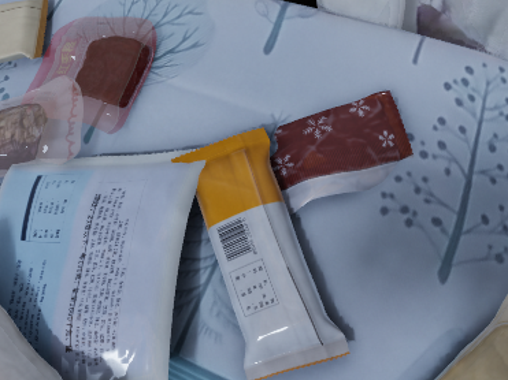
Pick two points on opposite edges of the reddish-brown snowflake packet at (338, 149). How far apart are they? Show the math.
Actual size: about 5.0 cm
Endpoints: (325, 110), (353, 191)
Size in pixels = sqrt((353 - 325)^2 + (191 - 110)^2) = 86 px
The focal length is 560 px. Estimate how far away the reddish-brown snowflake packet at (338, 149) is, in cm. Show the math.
Distance from the camera = focal length * actual size / size in pixels = 560 * 5.0 / 86 = 32.6 cm
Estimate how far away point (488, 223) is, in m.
0.28
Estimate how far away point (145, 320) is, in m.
0.26
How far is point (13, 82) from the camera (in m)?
0.38
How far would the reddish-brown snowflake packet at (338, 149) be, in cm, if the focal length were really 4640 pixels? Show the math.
Distance from the camera = focal length * actual size / size in pixels = 4640 * 5.0 / 86 = 269.8 cm
